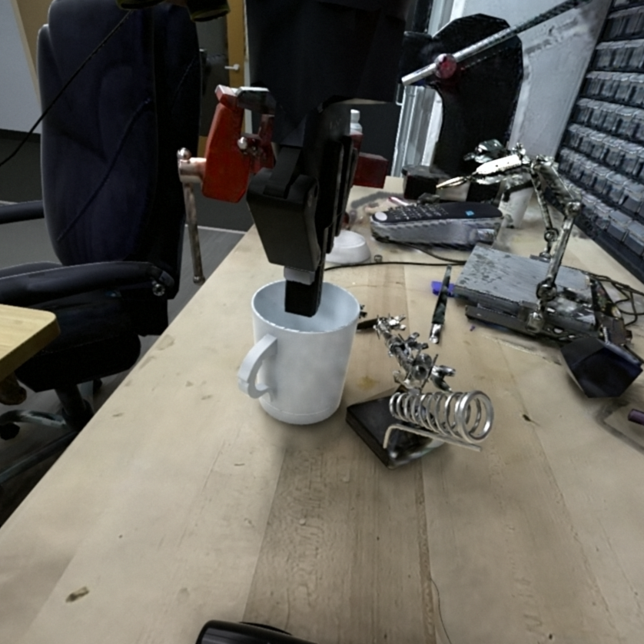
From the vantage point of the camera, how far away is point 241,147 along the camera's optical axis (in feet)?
1.850

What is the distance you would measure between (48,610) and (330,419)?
18.6 centimetres

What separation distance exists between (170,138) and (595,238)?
851mm

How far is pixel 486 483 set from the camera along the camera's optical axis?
0.266m

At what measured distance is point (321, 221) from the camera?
9.09 inches

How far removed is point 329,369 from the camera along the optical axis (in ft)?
0.897

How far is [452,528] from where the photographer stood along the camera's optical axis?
0.778ft

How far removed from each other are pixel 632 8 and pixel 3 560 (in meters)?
1.055

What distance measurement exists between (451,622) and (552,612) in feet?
0.178

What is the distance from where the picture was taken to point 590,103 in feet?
2.559

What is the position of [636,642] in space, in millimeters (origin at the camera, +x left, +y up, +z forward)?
(-155, -157, 191)

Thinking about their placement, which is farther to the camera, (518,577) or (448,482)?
(448,482)

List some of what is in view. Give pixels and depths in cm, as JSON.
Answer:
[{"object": "red bench vise", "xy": [240, 156], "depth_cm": 58.2}, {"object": "white mug", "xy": [296, 391], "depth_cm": 27.9}, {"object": "soldering stand", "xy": [406, 419], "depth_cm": 24.5}, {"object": "black power adapter", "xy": [604, 363], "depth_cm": 32.7}]

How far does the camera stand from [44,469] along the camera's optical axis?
4.072 ft

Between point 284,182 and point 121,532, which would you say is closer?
point 284,182

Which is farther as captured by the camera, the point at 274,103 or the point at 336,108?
the point at 274,103

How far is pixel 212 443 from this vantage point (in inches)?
11.02

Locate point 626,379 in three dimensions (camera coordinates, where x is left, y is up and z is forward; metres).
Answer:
(-0.256, -0.048, 0.337)
